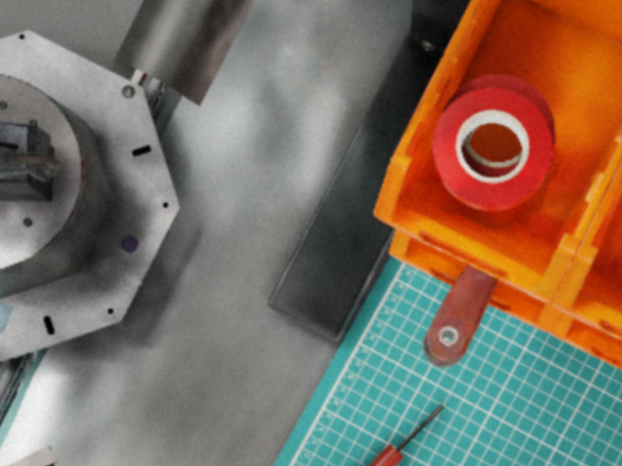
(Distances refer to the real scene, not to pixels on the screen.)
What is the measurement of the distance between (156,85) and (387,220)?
32.0 centimetres

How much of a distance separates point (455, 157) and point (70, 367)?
401 mm

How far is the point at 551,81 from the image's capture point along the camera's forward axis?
3.082 ft

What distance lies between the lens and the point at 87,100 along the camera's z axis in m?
1.152

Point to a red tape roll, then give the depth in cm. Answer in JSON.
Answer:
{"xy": [474, 184], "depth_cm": 86.0}

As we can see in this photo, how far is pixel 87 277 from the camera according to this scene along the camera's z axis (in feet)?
3.714

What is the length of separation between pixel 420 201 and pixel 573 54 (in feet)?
0.391

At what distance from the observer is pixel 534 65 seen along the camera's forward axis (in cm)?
94.1

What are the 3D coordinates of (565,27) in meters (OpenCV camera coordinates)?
(0.140, -0.113, 0.942)

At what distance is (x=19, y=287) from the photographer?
1.120 metres

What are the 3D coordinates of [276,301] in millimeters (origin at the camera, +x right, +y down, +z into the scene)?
(-23, 45, 1137)

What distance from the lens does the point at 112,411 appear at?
115.7 centimetres

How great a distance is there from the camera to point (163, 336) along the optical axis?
116.4cm

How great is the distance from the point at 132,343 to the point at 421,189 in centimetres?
31.0

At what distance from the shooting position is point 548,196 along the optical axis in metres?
0.932
